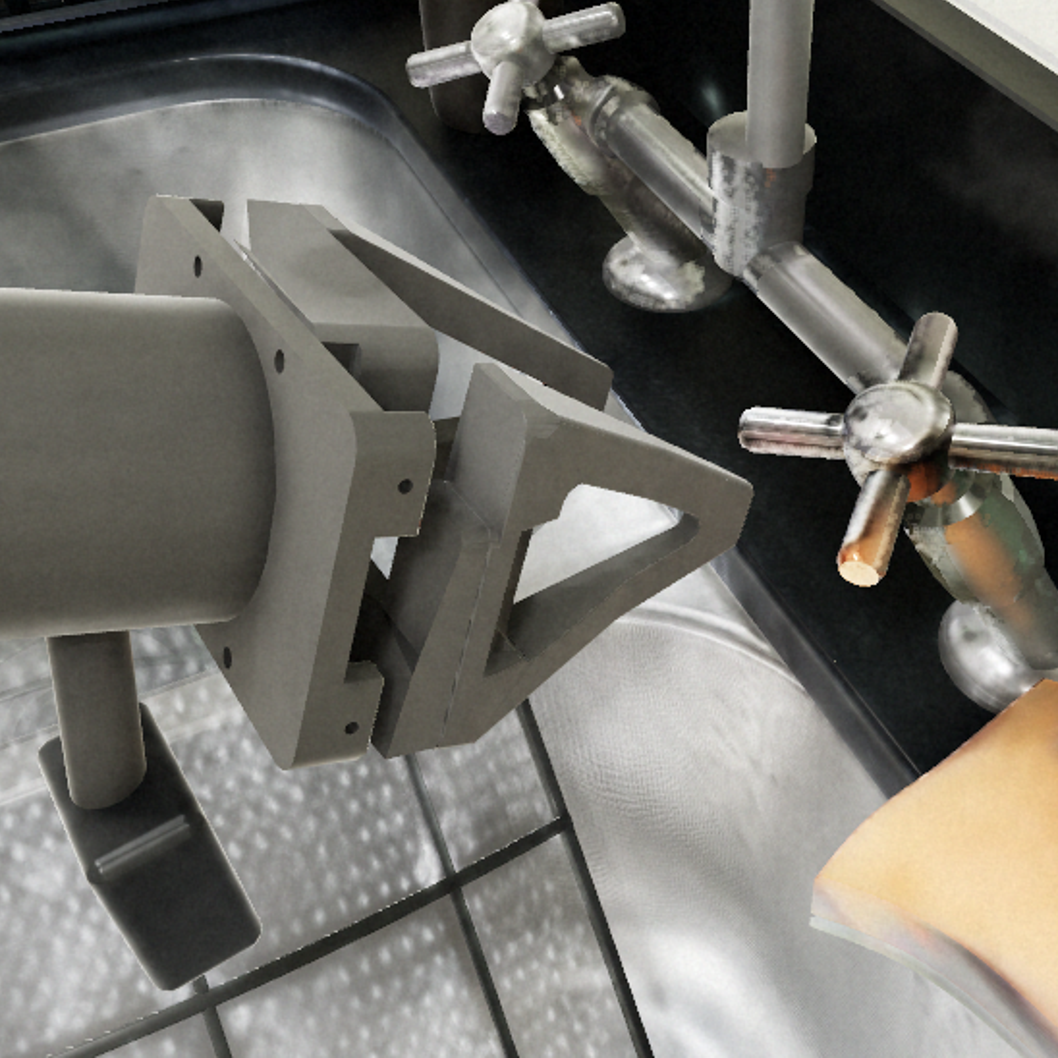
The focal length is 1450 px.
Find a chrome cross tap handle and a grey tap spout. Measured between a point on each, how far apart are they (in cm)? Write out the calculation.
Chrome cross tap handle: pixel (533, 41), depth ≈ 42.9 cm
Grey tap spout: pixel (773, 70), depth ≈ 34.9 cm
Difference in the image plane ≈ 7.4 cm
Depth difference = 42.9 − 34.9 = 8.0 cm
Distance = √(difference in the image plane² + depth difference²) = √(7.4² + 8.0²) = 10.9 cm
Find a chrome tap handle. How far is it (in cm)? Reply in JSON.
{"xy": [896, 462], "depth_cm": 29.2}
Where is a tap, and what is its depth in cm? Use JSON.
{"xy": [748, 226], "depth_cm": 38.1}
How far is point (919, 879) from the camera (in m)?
0.317
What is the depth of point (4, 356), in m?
0.214
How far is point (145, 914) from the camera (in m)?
0.272
